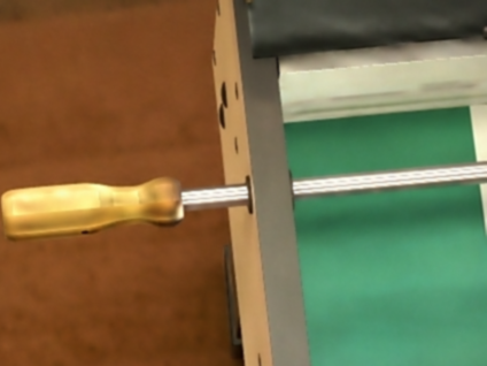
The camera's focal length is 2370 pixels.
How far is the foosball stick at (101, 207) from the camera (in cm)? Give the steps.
Real span ≈ 17.3 cm
Opposite edges: (2, 217), (248, 194)
Span in the image = sqrt((248 - 2)^2 + (217 - 194)^2) = 247 px
Distance from the camera = focal length * real span / span in the image = 2370 * 17.3 / 247 = 166.0 cm
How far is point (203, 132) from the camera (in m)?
2.54
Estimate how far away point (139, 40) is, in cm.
256.7
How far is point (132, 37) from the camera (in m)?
2.57
